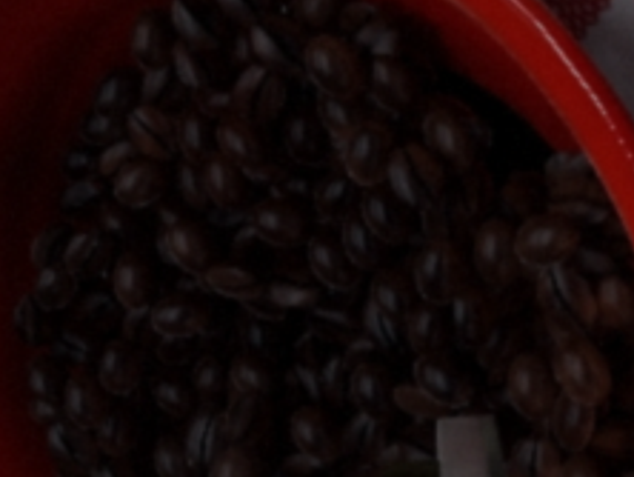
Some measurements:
10 cm: is the spot at pixel (326, 358) farther than that from the camera?
A: No
B: Yes

B

Is the spot at pixel (532, 349) farther from the camera than the spot at pixel (69, 427)?
A: Yes
B: No

B

Depth to the spot at pixel (421, 372), please.
A: 22.2 cm
B: 32.6 cm
C: 10.3 cm
D: 15.2 cm

A

Report the depth value at the spot at pixel (472, 192).
A: 21.2 cm
B: 14.2 cm
C: 9.5 cm

A

Find the depth of the spot at pixel (561, 444).
A: 20.7 cm
B: 42.2 cm
C: 4.9 cm
D: 10.1 cm

A

Give me the range from the camera to the spot at pixel (255, 424).
A: 24.1 cm
B: 72.9 cm
C: 41.9 cm

A

Give the 3D distance separating the spot at pixel (69, 427) and the spot at pixel (561, 444).
A: 4.6 cm
B: 9.6 cm
C: 6.6 cm

B

